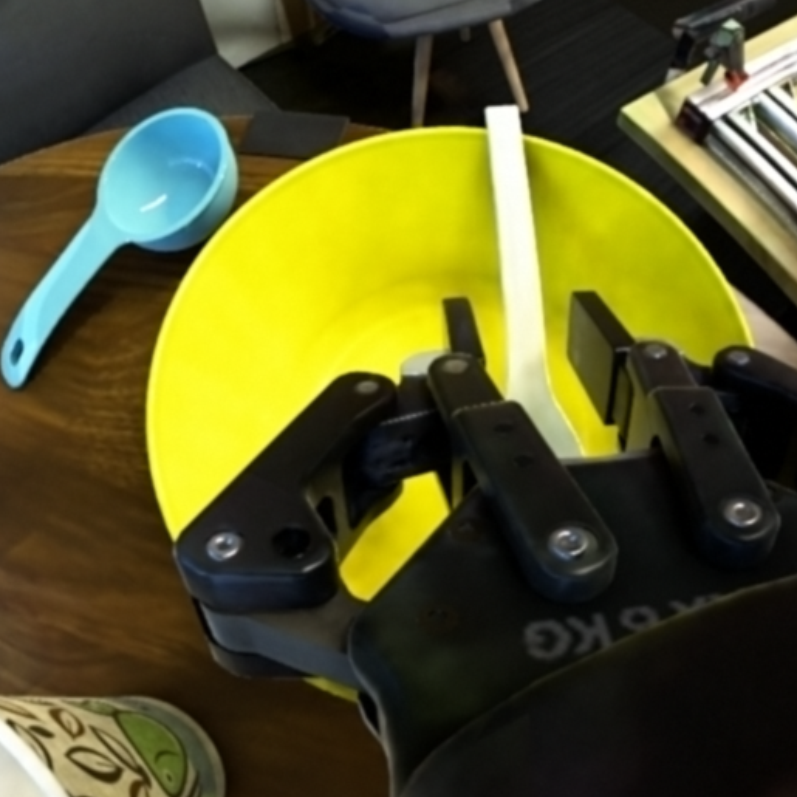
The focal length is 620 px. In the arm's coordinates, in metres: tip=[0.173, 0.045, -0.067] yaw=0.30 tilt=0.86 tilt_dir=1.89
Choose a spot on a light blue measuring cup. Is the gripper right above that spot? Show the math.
Light blue measuring cup: at (163, 160)
Spot straight below the gripper: (509, 355)
Offset right in the picture ≈ -0.140 m
Offset up in the picture ≈ 0.115 m
Picture right, in the arm's axes = (cos(yaw), sin(yaw)) = (cos(0.30), sin(0.30)) = (0.955, 0.296)
Picture up, in the arm's axes = (-sin(yaw), cos(yaw)) = (-0.296, 0.955)
Move = offset right * picture right + offset up * picture up = -0.140 * (0.955, 0.296) + 0.115 * (-0.296, 0.955) = (-0.168, 0.068) m
New position = tip + move = (0.173, 0.045) + (-0.168, 0.068) = (0.005, 0.113) m
Distance to move = sqrt((-0.168)^2 + 0.068^2) = 0.181 m
Lined up (within 0.02 m)? 0.181 >= 0.02, so no
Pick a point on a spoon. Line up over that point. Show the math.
Spoon: at (516, 228)
Spot straight below the gripper: (509, 355)
Offset right in the picture ≈ 0.005 m
Offset up in the picture ≈ 0.035 m
Picture right, in the arm's axes = (cos(yaw), sin(yaw)) = (cos(0.30), sin(0.30)) = (0.955, 0.296)
Picture up, in the arm's axes = (-sin(yaw), cos(yaw)) = (-0.296, 0.955)
Move = offset right * picture right + offset up * picture up = 0.005 * (0.955, 0.296) + 0.035 * (-0.296, 0.955) = (-0.006, 0.035) m
New position = tip + move = (0.173, 0.045) + (-0.006, 0.035) = (0.167, 0.080) m
Distance to move = sqrt((-0.006)^2 + 0.035^2) = 0.036 m
Lined up before moving (within 0.02 m)? 0.036 >= 0.02, so no
